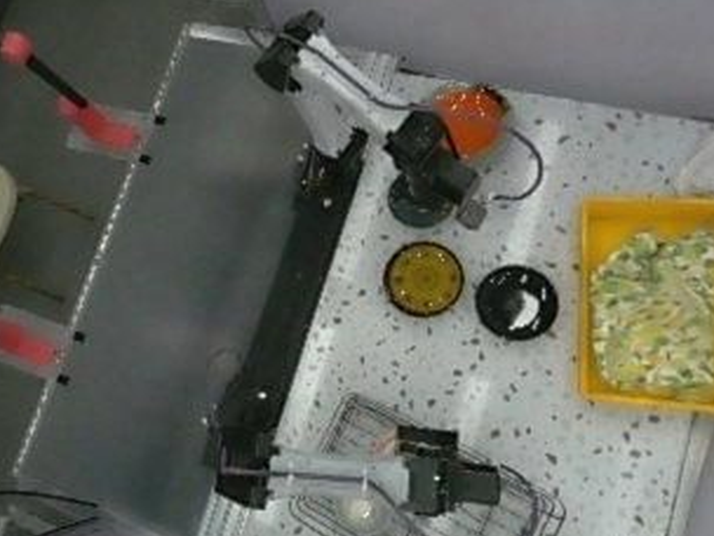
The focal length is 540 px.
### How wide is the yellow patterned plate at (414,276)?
Approx. 5.9 in

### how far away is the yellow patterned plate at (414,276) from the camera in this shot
Approx. 43.2 in

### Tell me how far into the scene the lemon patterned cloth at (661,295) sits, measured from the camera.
Approx. 36.1 in

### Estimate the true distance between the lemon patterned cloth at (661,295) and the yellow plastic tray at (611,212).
Approx. 7.5 in

